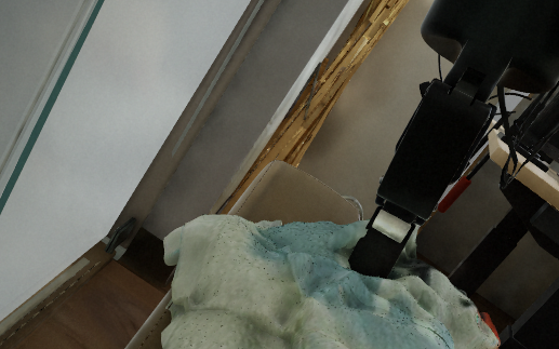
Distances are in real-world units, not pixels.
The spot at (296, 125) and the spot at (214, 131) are sixty-five centimetres apart.
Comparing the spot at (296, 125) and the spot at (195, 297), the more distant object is the spot at (296, 125).
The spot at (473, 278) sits one hundred fifty-one centimetres from the camera.
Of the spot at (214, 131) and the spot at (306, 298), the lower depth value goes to the spot at (306, 298).
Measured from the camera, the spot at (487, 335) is thirty centimetres away.
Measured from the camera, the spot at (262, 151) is two hundred six centimetres away.
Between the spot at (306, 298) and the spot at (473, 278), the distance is one hundred thirty-seven centimetres.
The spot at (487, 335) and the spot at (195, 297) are fifteen centimetres apart.
